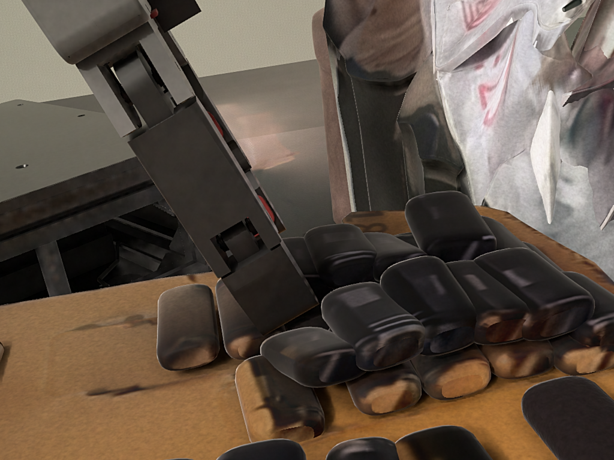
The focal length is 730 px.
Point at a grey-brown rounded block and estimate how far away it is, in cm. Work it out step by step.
Position in the image: (177, 332)
Edges: (157, 330), (217, 323)
Span in pixels = √((217 − 157)² + (330 − 323)²) = 60 px
Real span ≈ 3.7 cm
Distance = focal length × real span ÷ span in pixels = 730 × 3.7 ÷ 60 = 45.0 cm
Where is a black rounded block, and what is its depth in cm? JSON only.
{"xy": [453, 235], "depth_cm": 44.4}
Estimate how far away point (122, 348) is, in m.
0.482
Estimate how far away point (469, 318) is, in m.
0.379
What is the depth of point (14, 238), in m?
0.630
